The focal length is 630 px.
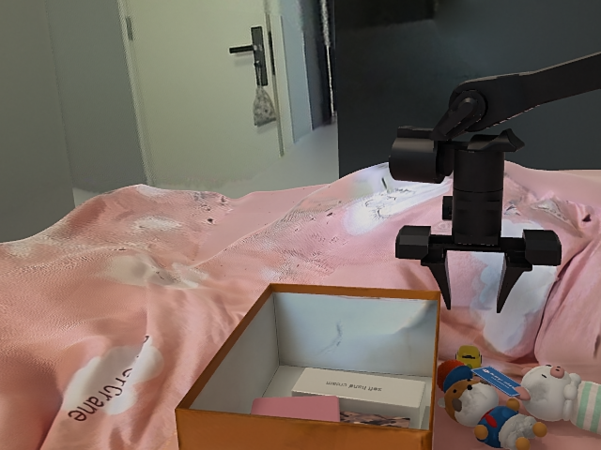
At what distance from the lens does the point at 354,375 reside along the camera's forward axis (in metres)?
0.712

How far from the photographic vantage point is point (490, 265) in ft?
2.777

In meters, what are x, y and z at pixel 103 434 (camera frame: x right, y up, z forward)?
(-0.206, -0.220, 0.657)

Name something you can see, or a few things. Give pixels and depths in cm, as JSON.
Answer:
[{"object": "plush keychain", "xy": [462, 401], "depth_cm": 65.3}, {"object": "pink duvet", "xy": [257, 237], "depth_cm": 121.7}, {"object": "white plush toy", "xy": [561, 401], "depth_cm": 64.1}]

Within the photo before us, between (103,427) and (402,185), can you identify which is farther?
(402,185)

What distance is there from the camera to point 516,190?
955mm

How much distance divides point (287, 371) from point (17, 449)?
31.8cm

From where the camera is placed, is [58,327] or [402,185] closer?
[58,327]

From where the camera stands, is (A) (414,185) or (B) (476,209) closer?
(B) (476,209)

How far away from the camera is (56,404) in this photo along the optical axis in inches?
26.97

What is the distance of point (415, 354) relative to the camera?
0.757 metres

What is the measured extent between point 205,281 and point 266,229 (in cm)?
19.9

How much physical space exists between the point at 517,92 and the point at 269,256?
59.0 cm

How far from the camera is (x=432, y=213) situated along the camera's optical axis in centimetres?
94.6

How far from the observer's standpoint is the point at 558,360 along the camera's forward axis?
0.794 m

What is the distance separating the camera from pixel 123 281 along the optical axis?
1005mm

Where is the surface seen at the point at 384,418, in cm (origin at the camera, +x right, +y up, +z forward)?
(8.7, -20.0, 64.5)

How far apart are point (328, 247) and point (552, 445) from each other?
0.499 meters
